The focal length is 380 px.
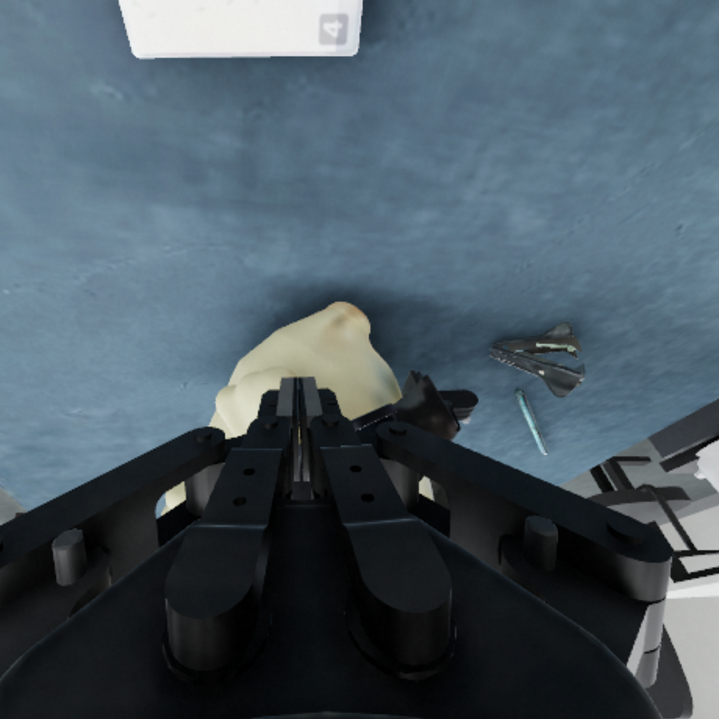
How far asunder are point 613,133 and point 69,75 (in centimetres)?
23.2

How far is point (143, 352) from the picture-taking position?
245 mm

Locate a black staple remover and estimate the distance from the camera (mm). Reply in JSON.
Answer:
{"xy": [560, 341], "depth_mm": 303}

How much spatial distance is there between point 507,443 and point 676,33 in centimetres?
38.5

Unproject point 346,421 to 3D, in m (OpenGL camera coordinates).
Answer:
(-0.007, -0.015, -0.116)

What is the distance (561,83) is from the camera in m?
0.155

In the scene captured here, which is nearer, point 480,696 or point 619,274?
point 480,696

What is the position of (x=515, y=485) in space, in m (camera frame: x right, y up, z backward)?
(0.029, -0.023, -0.093)

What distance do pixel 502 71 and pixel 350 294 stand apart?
5.21 inches

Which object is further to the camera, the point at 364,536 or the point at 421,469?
the point at 421,469

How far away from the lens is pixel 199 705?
49mm

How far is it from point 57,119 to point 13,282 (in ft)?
0.357

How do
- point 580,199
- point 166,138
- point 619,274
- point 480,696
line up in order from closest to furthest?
1. point 480,696
2. point 166,138
3. point 580,199
4. point 619,274

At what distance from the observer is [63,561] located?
0.065 meters

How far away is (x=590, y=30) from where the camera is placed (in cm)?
14.0

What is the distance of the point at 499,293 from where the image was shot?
0.849 feet

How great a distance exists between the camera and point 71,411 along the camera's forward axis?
0.291 metres

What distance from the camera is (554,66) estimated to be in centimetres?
14.8
